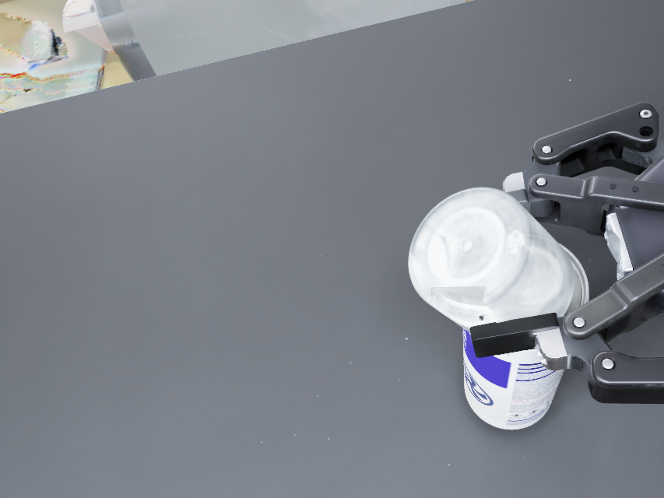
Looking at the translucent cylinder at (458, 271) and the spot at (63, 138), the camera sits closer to the translucent cylinder at (458, 271).
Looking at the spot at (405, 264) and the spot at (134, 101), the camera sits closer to the spot at (405, 264).
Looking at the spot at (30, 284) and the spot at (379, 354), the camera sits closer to the spot at (379, 354).
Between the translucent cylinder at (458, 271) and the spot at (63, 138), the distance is 50.6 centimetres.
